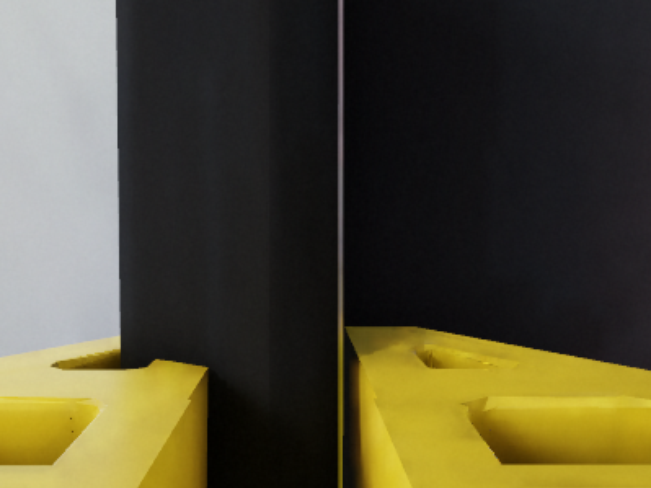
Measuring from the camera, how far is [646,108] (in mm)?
121

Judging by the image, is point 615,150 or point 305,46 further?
point 615,150

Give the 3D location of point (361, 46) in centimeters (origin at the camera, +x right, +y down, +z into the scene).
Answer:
(0.3, -1.7, 8.6)

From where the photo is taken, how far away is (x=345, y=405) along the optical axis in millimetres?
70

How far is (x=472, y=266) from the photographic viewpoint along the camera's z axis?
0.327ft

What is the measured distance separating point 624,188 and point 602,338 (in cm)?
1.8

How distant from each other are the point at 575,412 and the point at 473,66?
5.3cm

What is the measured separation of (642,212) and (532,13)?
32 millimetres

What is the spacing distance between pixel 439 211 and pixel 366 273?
0.011 meters

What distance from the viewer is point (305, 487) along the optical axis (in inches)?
2.25

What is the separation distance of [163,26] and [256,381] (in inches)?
0.81

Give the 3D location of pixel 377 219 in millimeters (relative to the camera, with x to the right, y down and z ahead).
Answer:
(5, -2, 90)

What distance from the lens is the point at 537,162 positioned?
106 mm

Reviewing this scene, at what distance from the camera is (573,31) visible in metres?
0.109

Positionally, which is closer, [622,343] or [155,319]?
[155,319]

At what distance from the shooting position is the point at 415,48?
0.091m

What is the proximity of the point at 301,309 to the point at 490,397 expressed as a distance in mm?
12

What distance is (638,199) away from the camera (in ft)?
0.398

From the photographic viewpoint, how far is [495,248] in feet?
0.335

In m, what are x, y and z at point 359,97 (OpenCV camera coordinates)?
(0.003, -0.013, 0.087)

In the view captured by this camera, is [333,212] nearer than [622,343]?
Yes
